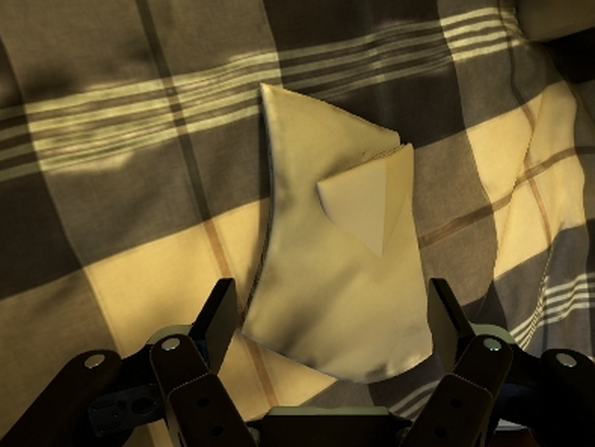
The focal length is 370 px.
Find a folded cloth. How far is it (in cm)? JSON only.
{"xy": [304, 293], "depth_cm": 25.1}
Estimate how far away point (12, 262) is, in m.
0.20
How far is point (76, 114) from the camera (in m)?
0.21
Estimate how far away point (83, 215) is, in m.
0.21
